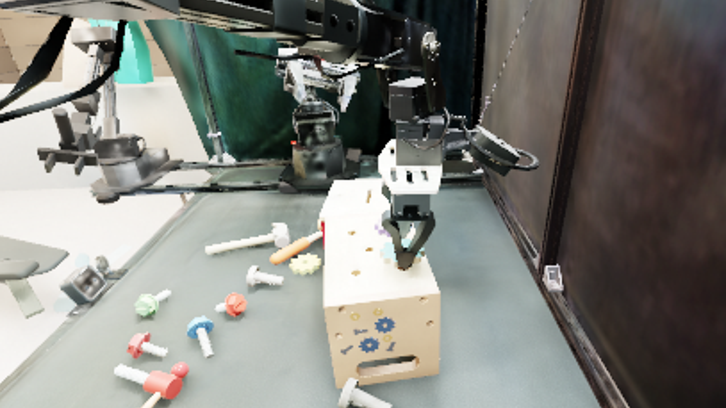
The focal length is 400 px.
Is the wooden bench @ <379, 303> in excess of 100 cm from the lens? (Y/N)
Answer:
N.
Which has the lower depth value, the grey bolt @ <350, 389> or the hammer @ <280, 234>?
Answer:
grey bolt
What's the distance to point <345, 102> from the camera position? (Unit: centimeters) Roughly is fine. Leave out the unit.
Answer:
69
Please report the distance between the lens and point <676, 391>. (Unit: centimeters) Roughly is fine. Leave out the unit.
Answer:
34
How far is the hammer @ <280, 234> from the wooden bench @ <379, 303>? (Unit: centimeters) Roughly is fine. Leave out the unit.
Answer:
40
